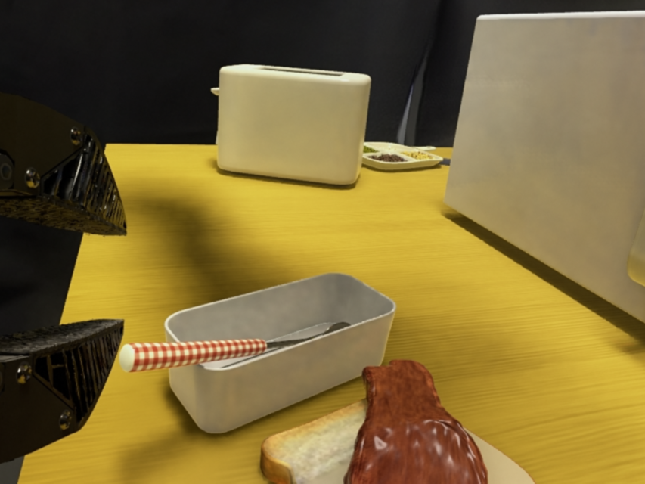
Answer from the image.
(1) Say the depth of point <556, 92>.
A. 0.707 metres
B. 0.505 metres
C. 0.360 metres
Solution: B
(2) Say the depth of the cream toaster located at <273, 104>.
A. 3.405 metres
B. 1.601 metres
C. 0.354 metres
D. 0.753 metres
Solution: D
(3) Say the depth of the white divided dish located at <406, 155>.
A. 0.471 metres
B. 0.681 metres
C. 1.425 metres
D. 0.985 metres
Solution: D
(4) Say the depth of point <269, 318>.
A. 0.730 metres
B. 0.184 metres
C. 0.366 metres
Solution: C
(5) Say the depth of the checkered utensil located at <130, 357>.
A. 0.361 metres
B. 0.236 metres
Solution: B
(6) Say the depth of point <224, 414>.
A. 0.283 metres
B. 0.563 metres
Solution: A
